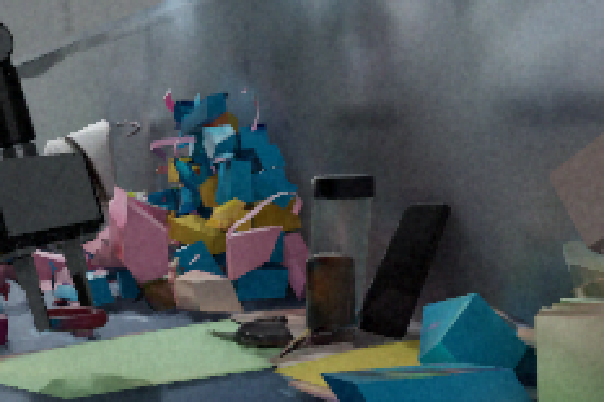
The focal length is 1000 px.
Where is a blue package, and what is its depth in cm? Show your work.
Position in the image: (390, 398)
Edge pixels: (337, 398), (520, 383)
Size in the image = √((520 − 337)² + (398 − 383)²) = 184 px
Actual size ≈ 15.2 cm
Depth = focal length × actual size ÷ size in the image = 1000 × 15.2 ÷ 184 = 82.6 cm
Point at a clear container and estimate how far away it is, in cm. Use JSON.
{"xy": [338, 250], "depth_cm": 111.4}
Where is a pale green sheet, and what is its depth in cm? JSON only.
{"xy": [146, 366], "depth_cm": 103.6}
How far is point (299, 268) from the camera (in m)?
1.380
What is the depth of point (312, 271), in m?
1.132
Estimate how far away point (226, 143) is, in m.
1.433
